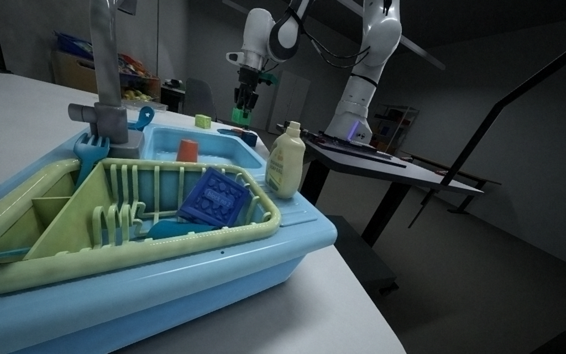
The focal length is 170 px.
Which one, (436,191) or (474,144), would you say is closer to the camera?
(474,144)

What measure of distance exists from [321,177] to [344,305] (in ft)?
1.931

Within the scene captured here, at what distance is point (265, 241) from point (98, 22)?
25.0cm

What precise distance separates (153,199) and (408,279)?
1.652m

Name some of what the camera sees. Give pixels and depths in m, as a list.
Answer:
- blue toy brush [142,123]: 0.337 m
- blue toy fork [80,150]: 0.163 m
- yellow green dish rack [22,213]: 0.108 m

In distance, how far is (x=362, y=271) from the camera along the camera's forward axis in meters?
0.906

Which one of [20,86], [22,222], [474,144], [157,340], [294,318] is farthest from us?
[20,86]

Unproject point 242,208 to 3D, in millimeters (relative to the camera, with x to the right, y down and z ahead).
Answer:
(-53, 42, 226)

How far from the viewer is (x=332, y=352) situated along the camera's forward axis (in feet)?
0.557

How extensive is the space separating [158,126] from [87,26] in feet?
5.910

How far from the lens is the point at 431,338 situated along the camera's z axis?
885 mm

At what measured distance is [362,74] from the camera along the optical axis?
643mm

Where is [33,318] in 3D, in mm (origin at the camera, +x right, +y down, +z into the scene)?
(-106, 60, 72)

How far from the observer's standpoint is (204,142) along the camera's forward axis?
0.416 metres

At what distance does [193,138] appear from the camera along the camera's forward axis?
400 mm

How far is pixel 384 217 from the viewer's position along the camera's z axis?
3.493ft

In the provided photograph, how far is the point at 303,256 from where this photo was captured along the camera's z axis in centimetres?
19.7

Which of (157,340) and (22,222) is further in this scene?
(157,340)
